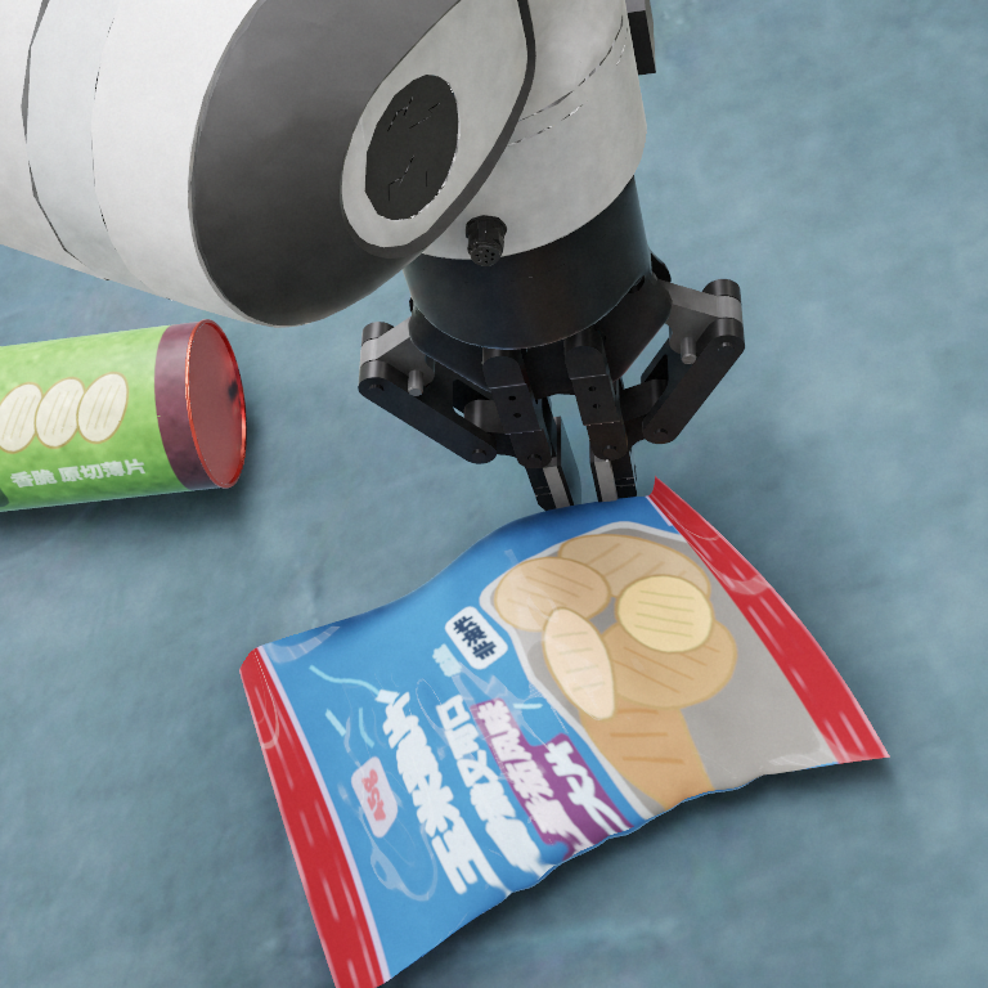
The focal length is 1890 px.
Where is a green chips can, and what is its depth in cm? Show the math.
Pixel: (167, 434)
Edge pixels: (110, 333), (127, 497)
Size in the image = sqrt((127 - 110)^2 + (497 - 333)^2) = 165 px
Real size ≈ 6.4 cm
Distance from the camera = focal length * real size / size in the image = 1890 * 6.4 / 165 = 73.3 cm
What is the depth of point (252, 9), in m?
0.381
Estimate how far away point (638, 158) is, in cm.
53.1
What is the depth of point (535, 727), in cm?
61.1
